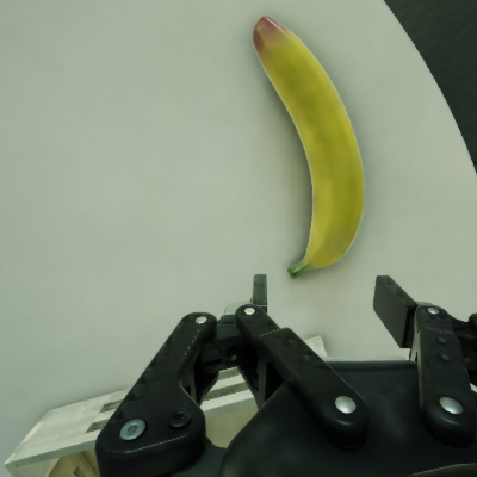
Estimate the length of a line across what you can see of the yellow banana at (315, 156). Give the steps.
Physical size ~ 15.0 cm
Edge pixels: (297, 37), (331, 263)
Size in pixels = sqrt((331 - 297)**2 + (263 - 37)**2) = 229 px
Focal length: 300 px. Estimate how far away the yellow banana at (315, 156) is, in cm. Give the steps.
Distance = focal length * physical size / size in pixels = 300 * 15.0 / 229 = 19.7 cm
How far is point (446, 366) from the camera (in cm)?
8.6
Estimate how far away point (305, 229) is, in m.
0.25
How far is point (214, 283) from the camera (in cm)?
26.2
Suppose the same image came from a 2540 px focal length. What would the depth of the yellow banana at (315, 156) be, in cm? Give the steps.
Distance = focal length * physical size / size in pixels = 2540 * 15.0 / 229 = 166.4 cm
